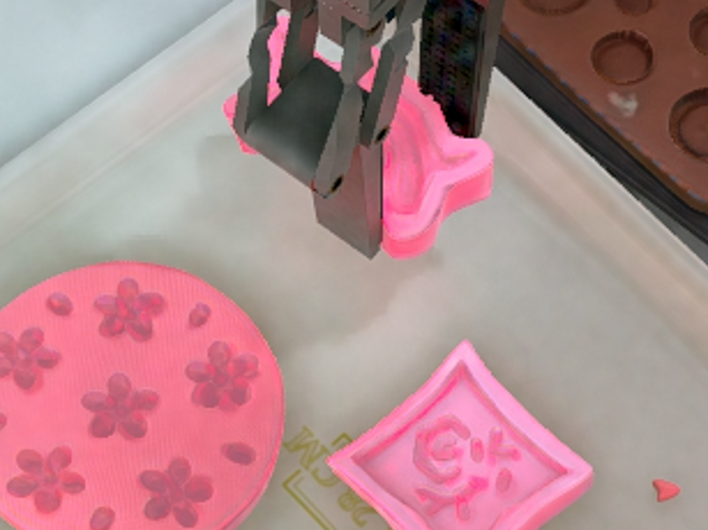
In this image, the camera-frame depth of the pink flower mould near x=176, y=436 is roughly 491 mm.
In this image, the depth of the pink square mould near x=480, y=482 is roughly 487 mm.
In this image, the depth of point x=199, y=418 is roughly 493 mm.
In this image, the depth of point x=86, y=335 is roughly 506 mm.
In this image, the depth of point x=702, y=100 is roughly 557 mm.
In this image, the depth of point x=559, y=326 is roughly 522 mm.
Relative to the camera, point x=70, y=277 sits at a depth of 515 mm.
